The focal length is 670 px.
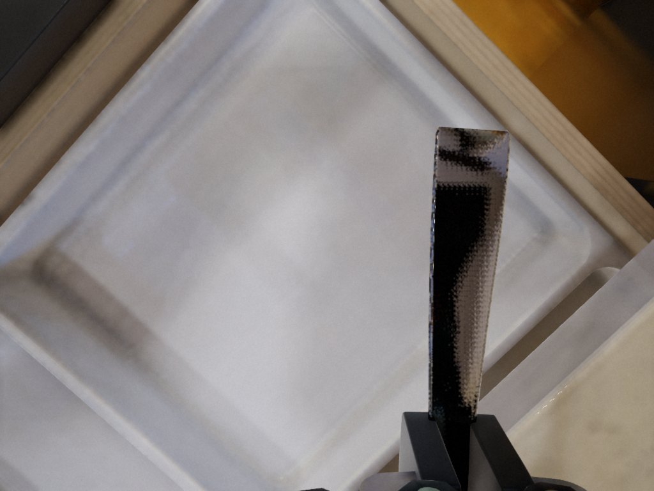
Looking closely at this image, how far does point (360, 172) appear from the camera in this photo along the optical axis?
0.37m

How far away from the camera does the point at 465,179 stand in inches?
6.09

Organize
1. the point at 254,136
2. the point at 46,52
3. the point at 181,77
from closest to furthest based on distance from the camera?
the point at 46,52
the point at 181,77
the point at 254,136

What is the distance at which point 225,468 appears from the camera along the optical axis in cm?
38.2

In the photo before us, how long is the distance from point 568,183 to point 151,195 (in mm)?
220

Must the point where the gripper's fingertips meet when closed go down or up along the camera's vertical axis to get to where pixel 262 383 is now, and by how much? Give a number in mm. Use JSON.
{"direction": "down", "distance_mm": 30}

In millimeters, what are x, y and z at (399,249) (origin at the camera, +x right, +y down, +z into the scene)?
(41, 2, 378)

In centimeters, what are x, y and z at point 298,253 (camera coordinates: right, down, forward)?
(-1.6, 0.5, 38.0)

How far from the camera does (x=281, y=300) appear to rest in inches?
15.15

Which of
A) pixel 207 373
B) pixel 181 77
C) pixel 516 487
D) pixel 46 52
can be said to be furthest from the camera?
pixel 207 373

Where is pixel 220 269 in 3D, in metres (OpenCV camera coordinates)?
(-0.061, 0.014, 0.382)

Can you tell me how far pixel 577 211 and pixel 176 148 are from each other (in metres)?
0.21

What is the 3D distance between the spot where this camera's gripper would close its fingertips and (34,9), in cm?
21.2

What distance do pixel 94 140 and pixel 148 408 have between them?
0.15m

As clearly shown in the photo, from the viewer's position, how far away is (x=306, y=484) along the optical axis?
1.269ft

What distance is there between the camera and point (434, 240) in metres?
0.16

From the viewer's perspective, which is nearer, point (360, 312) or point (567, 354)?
point (567, 354)

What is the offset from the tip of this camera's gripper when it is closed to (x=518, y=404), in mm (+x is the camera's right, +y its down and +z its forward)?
(39, 5, 73)

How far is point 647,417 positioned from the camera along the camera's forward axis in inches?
8.84

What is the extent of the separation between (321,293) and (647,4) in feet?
1.74

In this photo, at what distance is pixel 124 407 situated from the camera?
0.36 meters

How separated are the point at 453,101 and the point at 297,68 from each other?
0.296 ft

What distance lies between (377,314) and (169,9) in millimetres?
194

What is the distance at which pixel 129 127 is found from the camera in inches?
13.35

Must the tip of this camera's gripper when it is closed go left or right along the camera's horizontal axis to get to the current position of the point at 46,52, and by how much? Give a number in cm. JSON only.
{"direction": "left", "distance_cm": 14.0}

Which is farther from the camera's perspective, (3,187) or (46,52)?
(3,187)

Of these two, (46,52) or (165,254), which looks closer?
(46,52)
